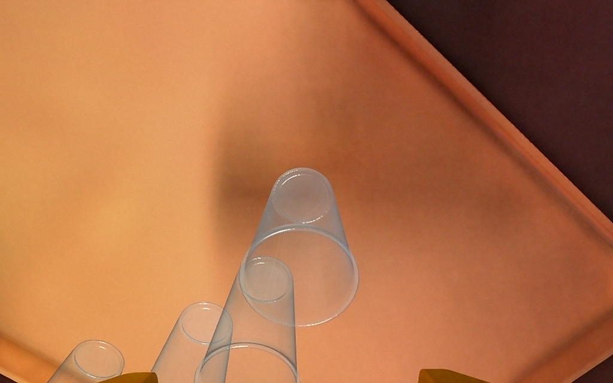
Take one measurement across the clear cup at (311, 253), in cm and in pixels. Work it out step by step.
Physical size ≈ 3.0 cm
Edge pixels: (256, 230), (359, 273)
Size in the image = √((359 − 256)² + (273 − 230)²) = 112 px
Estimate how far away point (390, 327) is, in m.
0.192
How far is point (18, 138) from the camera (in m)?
0.159
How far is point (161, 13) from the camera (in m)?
0.142
